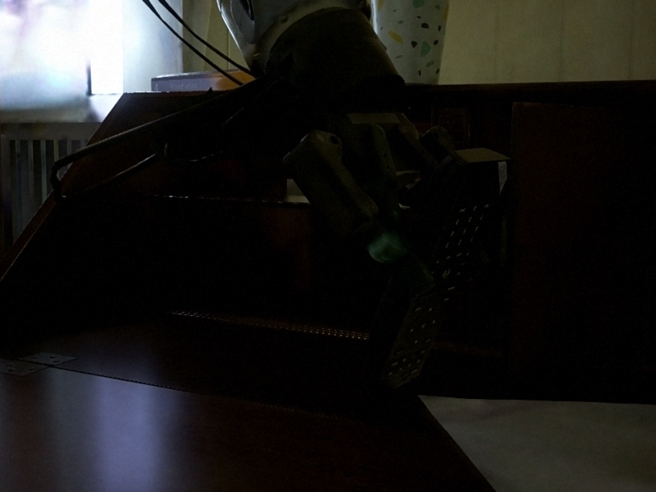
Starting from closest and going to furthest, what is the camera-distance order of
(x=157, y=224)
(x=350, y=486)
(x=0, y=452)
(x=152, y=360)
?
(x=350, y=486) → (x=0, y=452) → (x=152, y=360) → (x=157, y=224)

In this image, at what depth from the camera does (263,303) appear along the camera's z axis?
911 mm

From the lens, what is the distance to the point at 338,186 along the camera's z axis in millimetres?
400

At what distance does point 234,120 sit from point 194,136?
0.121 ft

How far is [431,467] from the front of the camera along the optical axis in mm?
445

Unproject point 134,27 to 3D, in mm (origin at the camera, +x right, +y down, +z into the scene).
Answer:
(-311, -351, 1200)

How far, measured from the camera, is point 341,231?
1.339ft

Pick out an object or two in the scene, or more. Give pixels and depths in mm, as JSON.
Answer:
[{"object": "small cabinet door", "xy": [595, 201], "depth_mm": 616}, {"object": "dark elongated block", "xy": [396, 330], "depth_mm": 433}]

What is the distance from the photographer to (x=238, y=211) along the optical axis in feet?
2.794

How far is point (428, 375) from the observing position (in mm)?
632

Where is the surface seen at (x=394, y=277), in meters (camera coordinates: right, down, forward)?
(0.038, 0.018, 0.421)

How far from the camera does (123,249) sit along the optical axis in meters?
0.866

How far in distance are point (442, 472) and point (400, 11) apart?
1.432 feet

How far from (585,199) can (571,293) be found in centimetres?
7.9

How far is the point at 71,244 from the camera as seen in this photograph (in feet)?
2.605

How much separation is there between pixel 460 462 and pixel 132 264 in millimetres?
542

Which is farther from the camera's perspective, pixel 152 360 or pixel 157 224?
pixel 157 224

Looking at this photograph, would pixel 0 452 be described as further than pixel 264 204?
No
